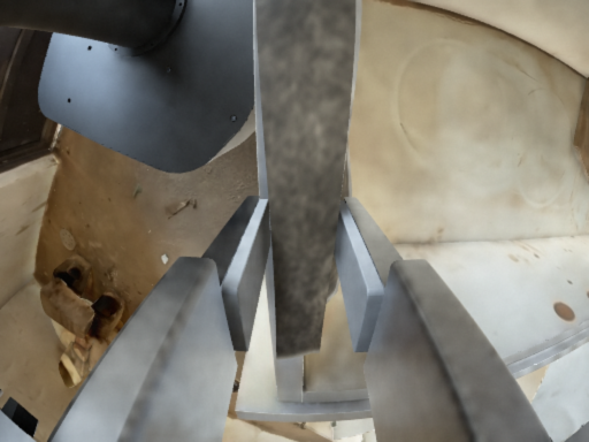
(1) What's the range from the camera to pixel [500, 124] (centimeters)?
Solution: 27.0 centimetres, roughly.
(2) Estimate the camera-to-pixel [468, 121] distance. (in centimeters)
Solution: It's about 27.3 centimetres away.
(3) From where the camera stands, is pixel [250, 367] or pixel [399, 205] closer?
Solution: Pixel [250, 367] is in front.
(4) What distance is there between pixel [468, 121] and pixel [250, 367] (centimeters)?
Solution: Looks like 37.9 centimetres.
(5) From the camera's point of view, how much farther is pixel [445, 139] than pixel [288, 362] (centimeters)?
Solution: About 14.3 centimetres further away.
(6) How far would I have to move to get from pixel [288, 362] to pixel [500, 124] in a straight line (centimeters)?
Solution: Close to 39.0 centimetres.
